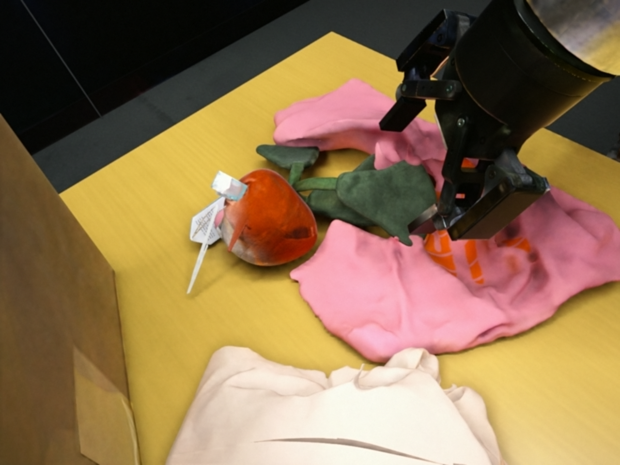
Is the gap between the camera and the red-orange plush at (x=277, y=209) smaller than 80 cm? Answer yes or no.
yes
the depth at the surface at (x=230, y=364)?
36 cm
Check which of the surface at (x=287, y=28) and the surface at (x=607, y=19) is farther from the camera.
the surface at (x=287, y=28)
